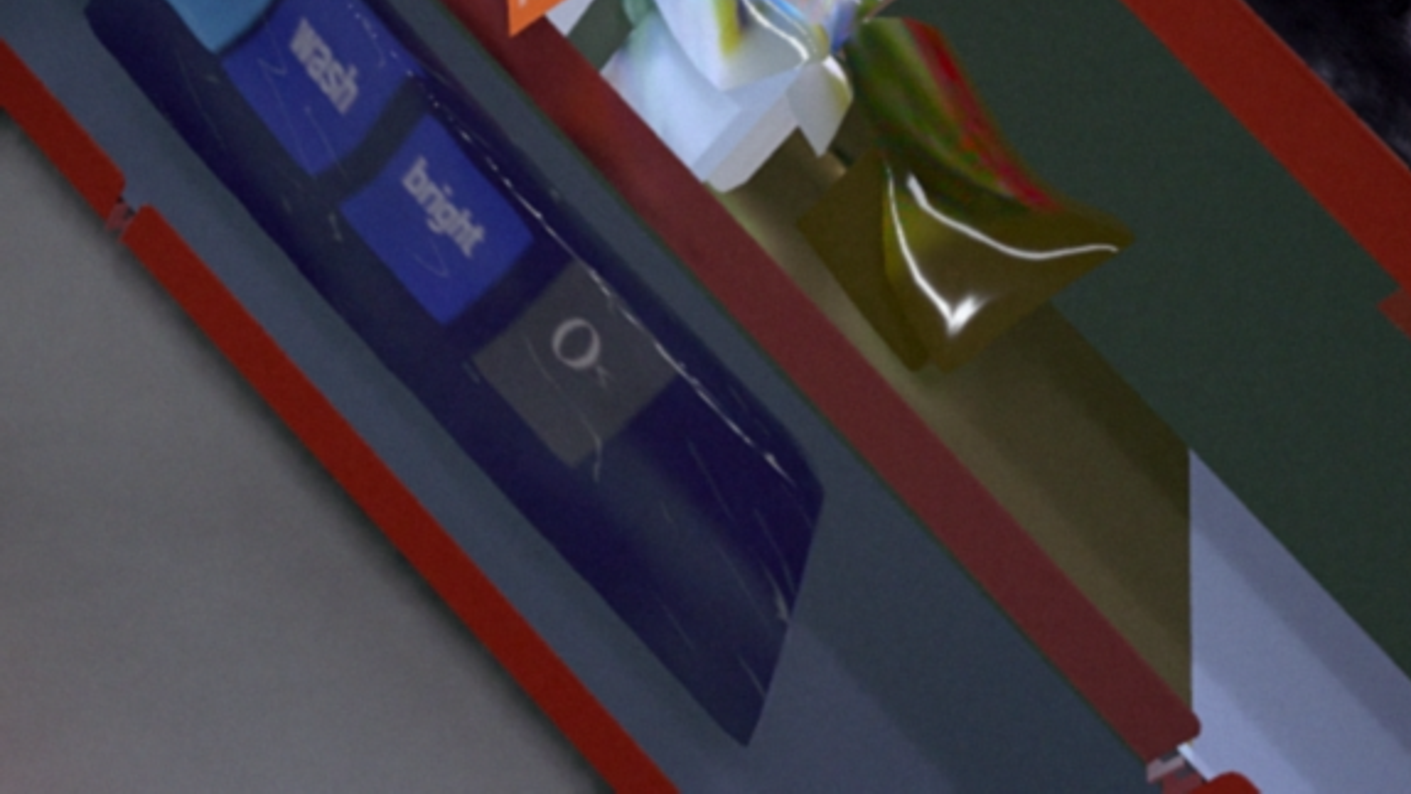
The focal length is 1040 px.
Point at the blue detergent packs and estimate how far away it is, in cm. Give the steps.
Position in the image: (529, 377)
Opposite edges: (381, 361), (563, 194)
Size in the image = sqrt((563 - 381)^2 + (361 - 194)^2) = 247 px
True size ≈ 20.0 cm
Distance from the camera = focal length * true size / size in the image = 1040 * 20.0 / 247 = 84.2 cm
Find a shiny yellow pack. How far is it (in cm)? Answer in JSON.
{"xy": [905, 217], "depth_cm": 83.4}
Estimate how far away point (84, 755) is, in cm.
65.2
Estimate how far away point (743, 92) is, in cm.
73.1
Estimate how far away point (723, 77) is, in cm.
70.4
